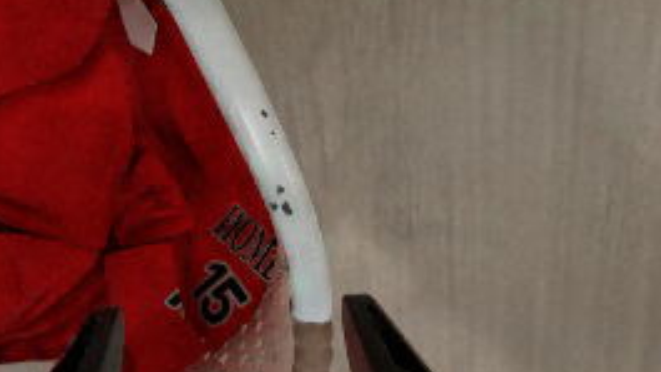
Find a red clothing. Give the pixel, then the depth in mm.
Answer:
(6, 71), 188 mm

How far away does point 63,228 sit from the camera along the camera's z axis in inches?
8.87

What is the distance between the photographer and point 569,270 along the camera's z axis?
12.17 inches

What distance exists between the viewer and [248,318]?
247mm

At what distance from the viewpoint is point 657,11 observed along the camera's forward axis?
28.6cm

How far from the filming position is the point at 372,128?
28.6cm

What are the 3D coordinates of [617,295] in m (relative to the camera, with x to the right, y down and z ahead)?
(0.140, 0.060, 0.314)

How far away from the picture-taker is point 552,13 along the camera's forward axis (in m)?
0.282

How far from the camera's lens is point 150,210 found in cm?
23.3

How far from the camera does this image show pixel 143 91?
254 mm

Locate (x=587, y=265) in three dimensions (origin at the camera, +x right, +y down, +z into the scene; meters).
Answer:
(0.124, 0.044, 0.309)
